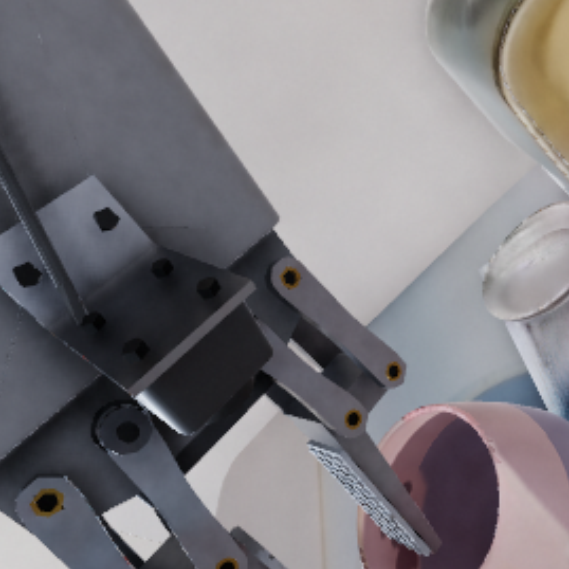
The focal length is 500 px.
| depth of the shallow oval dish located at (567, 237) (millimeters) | 282 |
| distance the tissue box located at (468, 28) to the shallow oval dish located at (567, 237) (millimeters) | 129 |
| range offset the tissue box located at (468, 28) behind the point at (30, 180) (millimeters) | 130 |
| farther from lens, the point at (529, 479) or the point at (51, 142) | point at (529, 479) |
